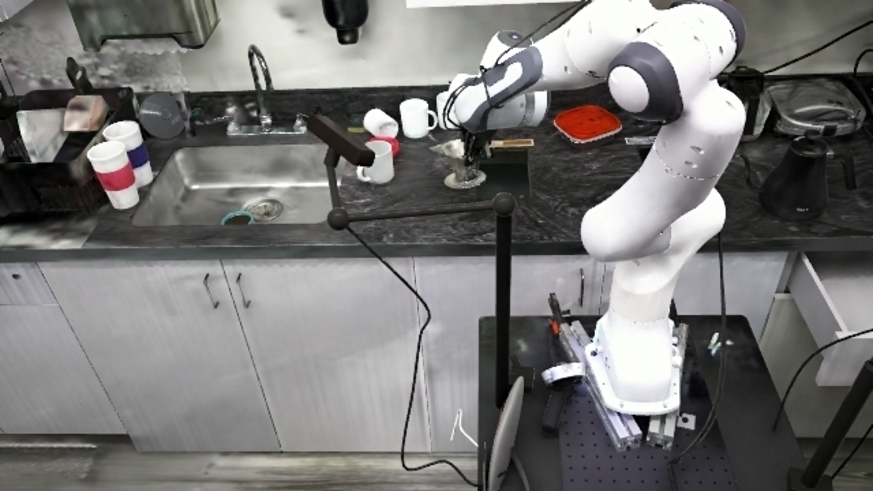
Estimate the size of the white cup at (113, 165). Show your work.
True size ≈ 17.4 cm
Edge pixels: (102, 143), (133, 205)
Size in the image = √((133 - 102)² + (205 - 143)²) = 69 px
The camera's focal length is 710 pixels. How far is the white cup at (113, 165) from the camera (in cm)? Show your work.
Distance = focal length × true size / size in the image = 710 × 17.4 / 69 = 179.0 cm
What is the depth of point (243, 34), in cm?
201.5
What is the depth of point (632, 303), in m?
1.279
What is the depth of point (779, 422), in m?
1.370
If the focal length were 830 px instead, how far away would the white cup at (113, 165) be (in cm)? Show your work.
Distance = focal length × true size / size in the image = 830 × 17.4 / 69 = 209.3 cm
